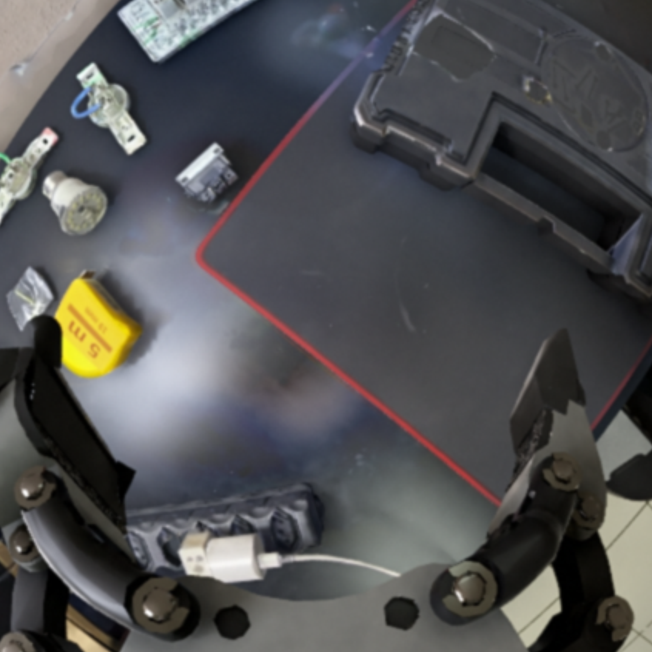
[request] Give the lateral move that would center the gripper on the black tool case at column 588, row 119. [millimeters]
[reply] Just about 207 mm right.
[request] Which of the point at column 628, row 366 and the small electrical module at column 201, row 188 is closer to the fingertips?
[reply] closer: the small electrical module at column 201, row 188
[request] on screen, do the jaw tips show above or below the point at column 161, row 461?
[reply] In the image, the jaw tips are above the point at column 161, row 461.
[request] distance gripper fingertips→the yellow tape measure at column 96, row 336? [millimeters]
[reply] Distance is 253 mm.
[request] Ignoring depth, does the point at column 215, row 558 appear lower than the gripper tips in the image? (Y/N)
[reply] Y.
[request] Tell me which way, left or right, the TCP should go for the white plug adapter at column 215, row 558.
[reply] Hmm, left.
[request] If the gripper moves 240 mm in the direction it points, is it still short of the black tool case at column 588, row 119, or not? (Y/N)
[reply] N.
